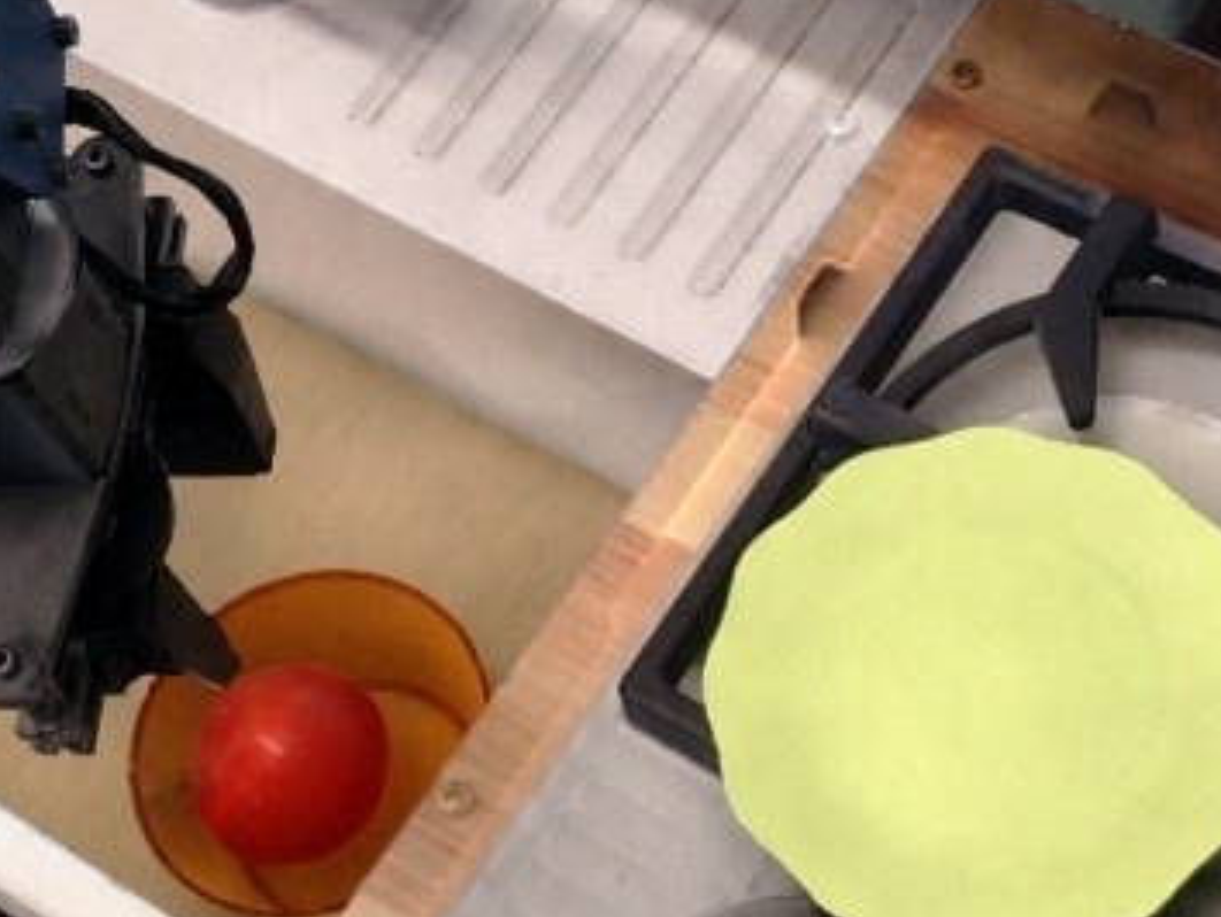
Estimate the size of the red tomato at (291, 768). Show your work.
Actual size ≈ 4.5 cm
Edge pixels: (291, 661), (291, 867)
Size in pixels = 867 − 661 = 206 px
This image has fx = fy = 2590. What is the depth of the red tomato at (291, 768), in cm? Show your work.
Distance from the camera = focal length × actual size ÷ size in pixels = 2590 × 4.5 ÷ 206 = 56.6 cm
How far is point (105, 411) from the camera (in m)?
0.404
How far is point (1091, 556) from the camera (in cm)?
46.0
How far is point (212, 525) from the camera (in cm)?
63.7
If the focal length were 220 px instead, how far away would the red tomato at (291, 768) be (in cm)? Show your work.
Distance from the camera = focal length × actual size ÷ size in pixels = 220 × 4.5 ÷ 206 = 4.8 cm
